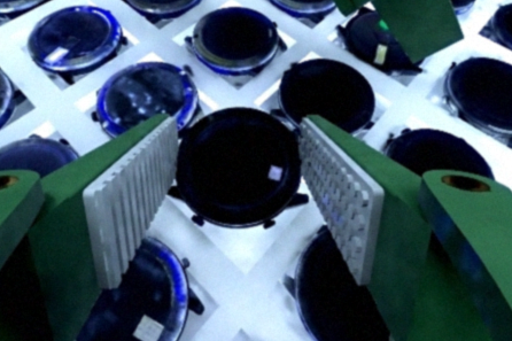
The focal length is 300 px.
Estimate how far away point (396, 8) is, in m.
0.122
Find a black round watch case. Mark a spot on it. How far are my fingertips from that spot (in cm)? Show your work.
Where the fingertips would meet: at (238, 143), depth ≈ 12.0 cm
Black round watch case: at (229, 175), depth ≈ 11.4 cm
Forward = object depth - fingertip depth = 11.4 - 12.0 = -0.6 cm
Right of the fingertips ≈ -0.3 cm
Down from the fingertips ≈ 1.2 cm
Straight-line distance = √(forward² + right² + down²) = √((-0.6)² + (-0.3)² + 1.2²) = 1.4 cm
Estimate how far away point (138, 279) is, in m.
0.112
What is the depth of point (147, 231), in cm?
13.2
